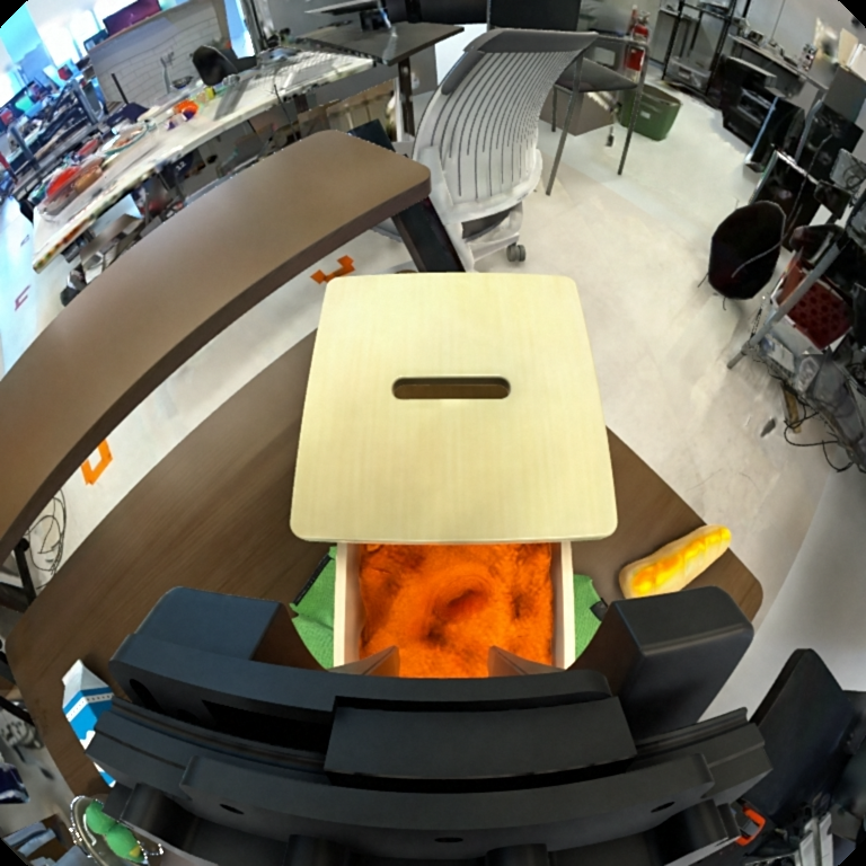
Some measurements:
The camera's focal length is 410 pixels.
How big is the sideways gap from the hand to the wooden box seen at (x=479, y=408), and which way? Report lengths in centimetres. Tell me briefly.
Just about 1.6 cm to the right.

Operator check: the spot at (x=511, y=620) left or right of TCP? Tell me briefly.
Confirmed: right.

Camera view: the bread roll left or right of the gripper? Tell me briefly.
The bread roll? right.

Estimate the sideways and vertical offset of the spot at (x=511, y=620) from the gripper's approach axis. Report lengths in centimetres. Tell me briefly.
It's 3.4 cm to the right and 2.2 cm down.

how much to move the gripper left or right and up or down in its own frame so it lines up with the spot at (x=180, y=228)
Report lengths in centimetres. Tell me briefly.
It's 19.9 cm to the left and 19.3 cm up.

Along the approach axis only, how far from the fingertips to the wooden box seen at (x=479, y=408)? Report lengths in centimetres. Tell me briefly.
7.9 cm or so.

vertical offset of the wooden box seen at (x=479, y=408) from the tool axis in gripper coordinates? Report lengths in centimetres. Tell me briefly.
The gripper should go 7.6 cm up.

